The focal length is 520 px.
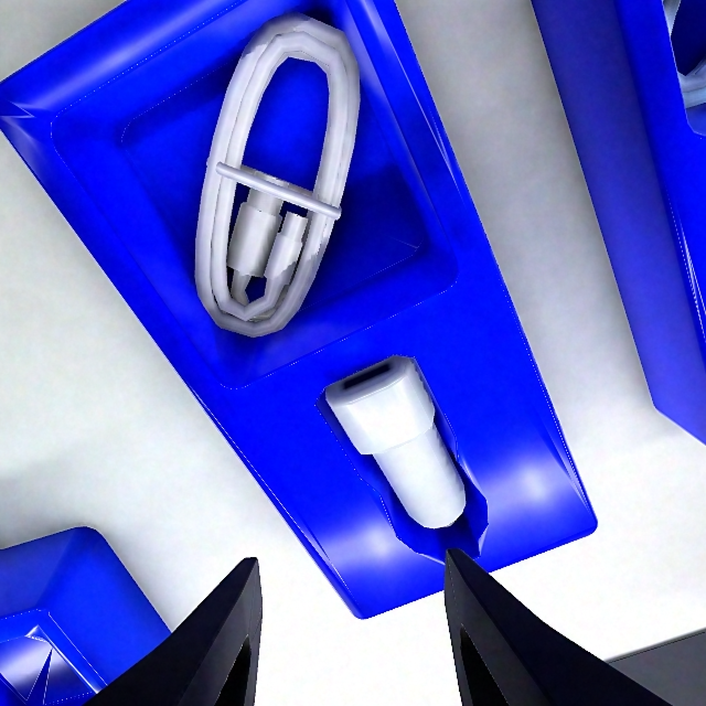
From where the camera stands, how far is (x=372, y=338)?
11.9 centimetres

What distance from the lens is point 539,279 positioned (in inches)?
5.80

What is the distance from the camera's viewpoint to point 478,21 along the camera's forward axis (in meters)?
0.121

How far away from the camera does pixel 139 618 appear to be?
0.186m

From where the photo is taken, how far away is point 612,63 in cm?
10.3

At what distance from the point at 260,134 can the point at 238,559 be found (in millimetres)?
143

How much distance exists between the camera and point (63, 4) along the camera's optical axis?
0.117m

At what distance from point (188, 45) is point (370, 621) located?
7.78 inches

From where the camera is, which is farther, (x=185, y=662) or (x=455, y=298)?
(x=455, y=298)

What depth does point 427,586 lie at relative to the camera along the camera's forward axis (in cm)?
15.2

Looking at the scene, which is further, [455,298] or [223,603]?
[455,298]

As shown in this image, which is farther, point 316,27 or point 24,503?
point 24,503

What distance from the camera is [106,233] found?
108mm

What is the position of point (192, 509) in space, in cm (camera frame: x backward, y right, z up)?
(-17.7, -5.5, -5.4)

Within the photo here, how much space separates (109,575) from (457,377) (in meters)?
0.141

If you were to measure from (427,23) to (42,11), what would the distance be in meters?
0.088

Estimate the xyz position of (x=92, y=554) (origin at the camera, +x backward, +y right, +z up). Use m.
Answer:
(-0.173, -0.087, -0.067)
